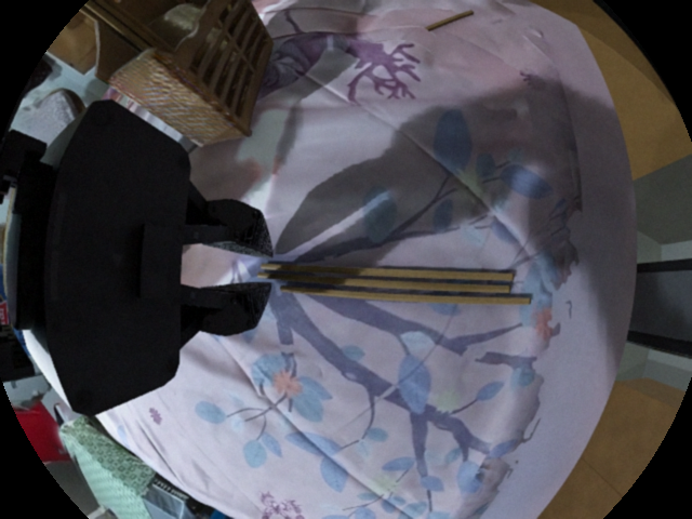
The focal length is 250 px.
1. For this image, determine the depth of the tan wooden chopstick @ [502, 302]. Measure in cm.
17.1 centimetres from the camera.
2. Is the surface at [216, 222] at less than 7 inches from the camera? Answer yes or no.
Yes.
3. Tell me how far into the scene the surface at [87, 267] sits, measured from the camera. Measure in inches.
It's roughly 1.4 inches from the lens.
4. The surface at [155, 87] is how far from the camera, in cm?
Around 11.9 centimetres.
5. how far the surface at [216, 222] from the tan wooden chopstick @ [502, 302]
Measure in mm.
About 204 millimetres.
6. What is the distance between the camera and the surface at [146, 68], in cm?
The surface at [146, 68] sits about 9.7 centimetres away.
